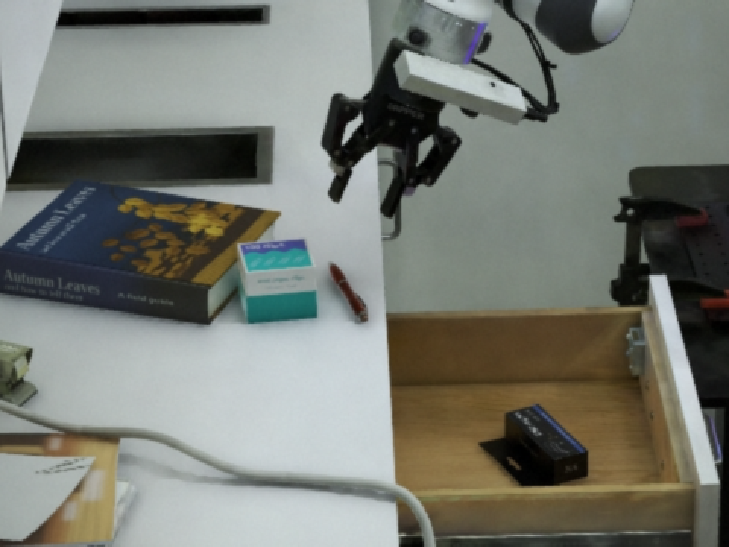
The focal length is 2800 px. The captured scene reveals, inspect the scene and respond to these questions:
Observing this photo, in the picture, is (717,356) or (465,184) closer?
(717,356)

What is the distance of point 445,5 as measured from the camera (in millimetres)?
2699

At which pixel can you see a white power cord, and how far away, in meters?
(325,480), 2.521 meters

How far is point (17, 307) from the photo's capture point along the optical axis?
286.3cm

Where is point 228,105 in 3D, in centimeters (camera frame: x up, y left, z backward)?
(19.9, 16.1, -332.7)

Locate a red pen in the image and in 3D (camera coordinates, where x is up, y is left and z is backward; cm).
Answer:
[362,307], at (-3.4, 0.2, -282.0)

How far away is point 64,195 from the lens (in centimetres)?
299.8

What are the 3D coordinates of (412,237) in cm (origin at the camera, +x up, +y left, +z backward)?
(5.1, -6.8, -400.2)

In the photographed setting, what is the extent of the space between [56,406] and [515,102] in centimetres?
52.8

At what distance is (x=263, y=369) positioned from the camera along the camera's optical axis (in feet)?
8.964

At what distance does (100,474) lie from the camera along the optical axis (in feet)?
8.214

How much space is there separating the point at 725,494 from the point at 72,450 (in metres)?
0.982

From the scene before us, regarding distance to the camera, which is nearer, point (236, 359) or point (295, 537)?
point (295, 537)

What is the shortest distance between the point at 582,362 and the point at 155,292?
492 mm

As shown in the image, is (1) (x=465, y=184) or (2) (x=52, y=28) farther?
(1) (x=465, y=184)

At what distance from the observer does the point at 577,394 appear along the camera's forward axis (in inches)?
118.15

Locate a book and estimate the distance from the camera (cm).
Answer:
(149, 269), 284.0 cm

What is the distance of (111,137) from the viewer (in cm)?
325.1

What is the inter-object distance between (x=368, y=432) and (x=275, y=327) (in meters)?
0.235

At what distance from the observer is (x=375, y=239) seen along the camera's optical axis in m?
2.991

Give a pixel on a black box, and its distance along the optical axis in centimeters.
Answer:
(542,452), 283.7 centimeters
